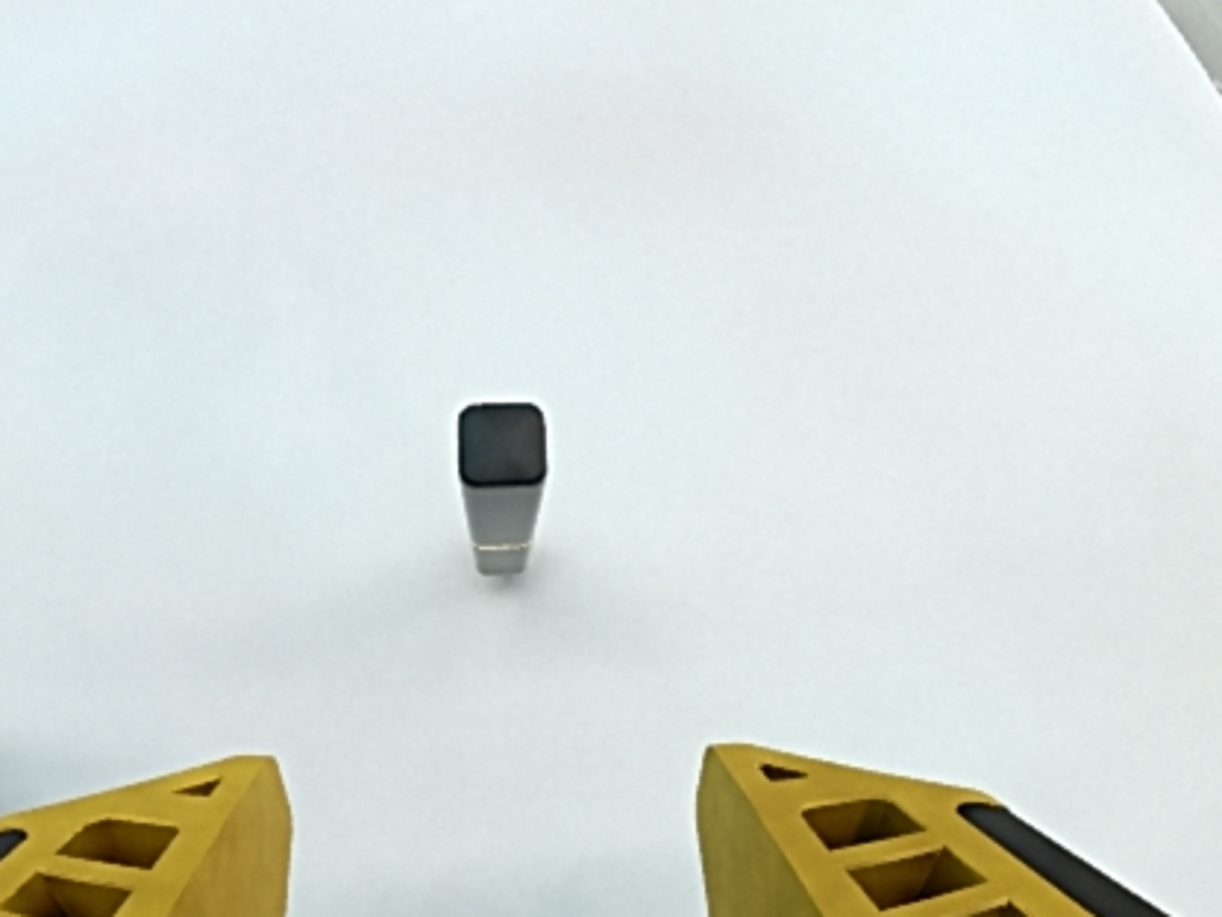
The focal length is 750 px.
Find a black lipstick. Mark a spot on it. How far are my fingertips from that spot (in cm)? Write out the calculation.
Where the fingertips would meet: pixel (491, 779), depth ~ 8.9 cm
Black lipstick: pixel (521, 468), depth ~ 12.0 cm
Ahead = object depth - fingertip depth = 12.0 - 8.9 = 3.1 cm
Right of the fingertips ~ 0.4 cm
Down from the fingertips ~ -3.9 cm
Distance = sqrt(ahead**2 + right**2 + down**2) = sqrt(3.1**2 + 0.4**2 + (-3.9)**2) = 5.0 cm
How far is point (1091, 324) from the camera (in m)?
0.246
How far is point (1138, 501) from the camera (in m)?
0.223
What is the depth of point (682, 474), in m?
0.223
